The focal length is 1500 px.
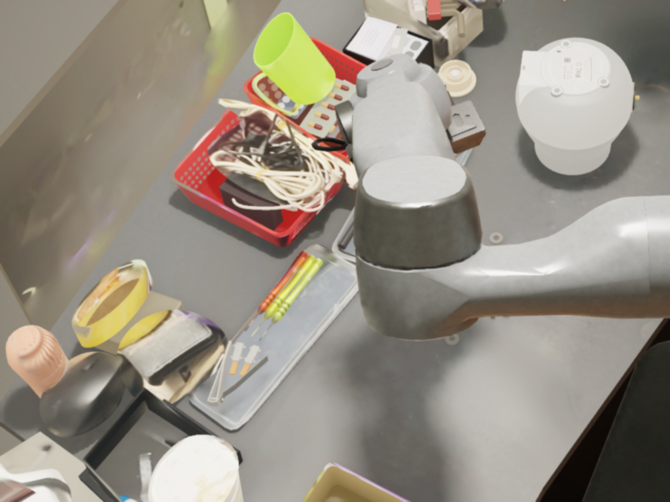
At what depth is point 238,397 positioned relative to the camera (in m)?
1.70

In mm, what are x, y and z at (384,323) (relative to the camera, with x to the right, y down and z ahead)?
(35, 52, 1076)

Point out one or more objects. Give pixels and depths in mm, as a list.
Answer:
- rounded white container (581, 101): 1702 mm
- yellow tape roll (123, 295): 1750 mm
- yellow-green precision screwdriver (308, 264): 1776 mm
- green mug (290, 73): 1833 mm

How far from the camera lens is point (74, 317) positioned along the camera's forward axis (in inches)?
66.91

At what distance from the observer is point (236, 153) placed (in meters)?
1.82

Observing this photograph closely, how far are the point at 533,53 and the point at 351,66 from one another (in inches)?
10.29

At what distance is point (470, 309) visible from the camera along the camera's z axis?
3.472 ft

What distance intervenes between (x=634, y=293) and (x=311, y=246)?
0.79 meters

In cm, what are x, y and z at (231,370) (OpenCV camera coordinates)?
(-11.8, 13.7, 171.3)

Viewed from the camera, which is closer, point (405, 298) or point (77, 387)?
point (405, 298)

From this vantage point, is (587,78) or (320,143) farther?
(320,143)

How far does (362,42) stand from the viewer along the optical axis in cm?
190.2

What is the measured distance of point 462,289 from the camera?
3.447 feet

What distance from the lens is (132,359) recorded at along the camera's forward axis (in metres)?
1.70

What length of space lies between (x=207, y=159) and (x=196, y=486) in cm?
50.4

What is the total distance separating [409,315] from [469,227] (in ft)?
0.24

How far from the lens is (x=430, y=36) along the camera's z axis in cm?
189.7

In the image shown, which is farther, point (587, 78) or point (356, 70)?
point (356, 70)
